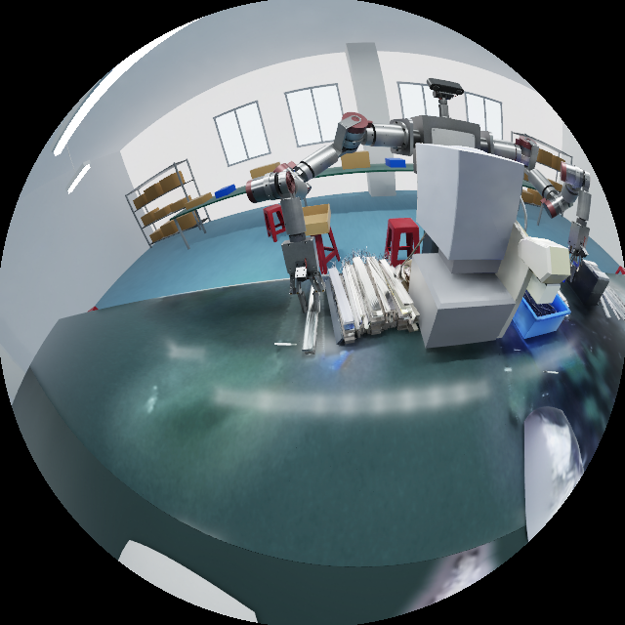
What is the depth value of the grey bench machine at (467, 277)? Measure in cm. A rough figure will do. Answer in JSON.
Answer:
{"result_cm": 42}
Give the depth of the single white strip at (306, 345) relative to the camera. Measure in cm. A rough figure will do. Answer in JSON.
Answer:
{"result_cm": 55}
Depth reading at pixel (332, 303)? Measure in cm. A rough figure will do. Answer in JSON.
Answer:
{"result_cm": 64}
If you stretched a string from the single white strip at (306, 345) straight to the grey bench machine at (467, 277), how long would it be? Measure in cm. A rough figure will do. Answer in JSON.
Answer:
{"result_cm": 44}
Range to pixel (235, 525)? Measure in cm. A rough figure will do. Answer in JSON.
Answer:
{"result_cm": 26}
